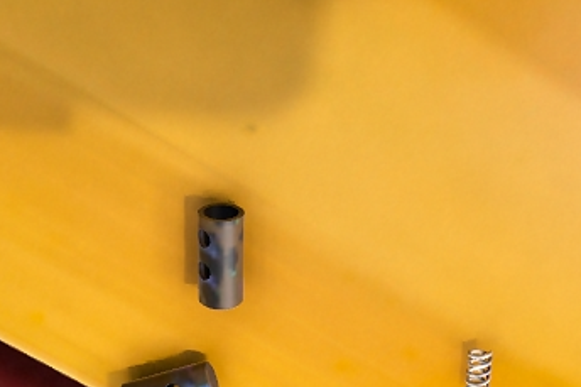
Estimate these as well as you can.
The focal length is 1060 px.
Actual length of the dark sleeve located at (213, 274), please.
20 millimetres
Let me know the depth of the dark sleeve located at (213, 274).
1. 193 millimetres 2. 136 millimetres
1.
